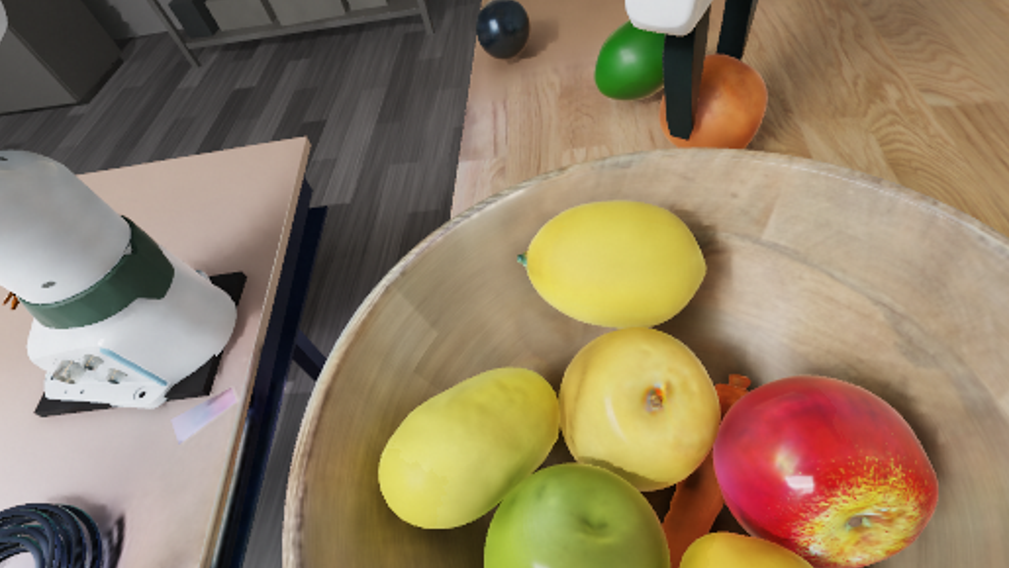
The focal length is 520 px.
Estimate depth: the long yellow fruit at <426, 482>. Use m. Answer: approx. 0.203 meters
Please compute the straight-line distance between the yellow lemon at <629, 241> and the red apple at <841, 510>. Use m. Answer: approx. 0.135 meters
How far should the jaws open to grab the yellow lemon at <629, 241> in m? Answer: approx. 0.073 meters
